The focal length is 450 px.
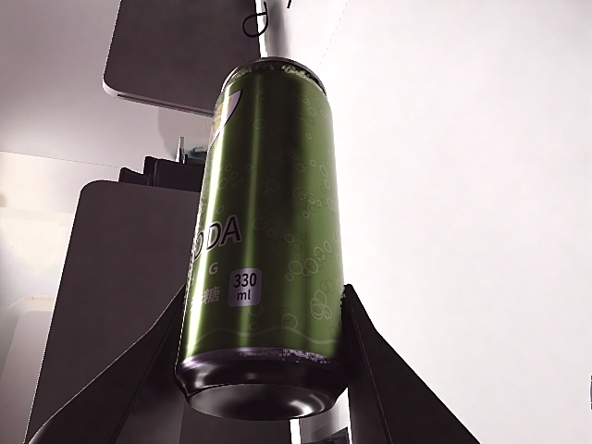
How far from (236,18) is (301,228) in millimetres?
1117

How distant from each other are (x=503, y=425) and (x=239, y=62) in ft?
3.027

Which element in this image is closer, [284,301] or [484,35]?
[284,301]

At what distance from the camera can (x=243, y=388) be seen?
15.7cm

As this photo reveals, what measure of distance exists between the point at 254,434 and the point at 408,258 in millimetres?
340

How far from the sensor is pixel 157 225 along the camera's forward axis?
73.0 cm

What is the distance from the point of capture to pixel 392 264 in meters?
0.453

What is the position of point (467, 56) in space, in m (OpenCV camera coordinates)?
(0.143, -0.138, 0.377)

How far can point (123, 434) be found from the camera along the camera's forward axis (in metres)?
0.110

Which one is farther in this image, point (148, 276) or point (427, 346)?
point (148, 276)

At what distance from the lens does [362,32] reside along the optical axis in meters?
0.583

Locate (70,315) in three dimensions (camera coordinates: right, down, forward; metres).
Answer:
(-0.302, 0.126, 0.606)

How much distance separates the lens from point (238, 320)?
5.13 inches

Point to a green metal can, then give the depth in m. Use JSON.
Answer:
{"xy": [254, 325], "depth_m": 0.129}

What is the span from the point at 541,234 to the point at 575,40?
0.122 metres

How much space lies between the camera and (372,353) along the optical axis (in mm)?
133

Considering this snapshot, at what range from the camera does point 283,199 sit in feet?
0.514

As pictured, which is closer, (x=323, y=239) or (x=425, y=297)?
(x=323, y=239)
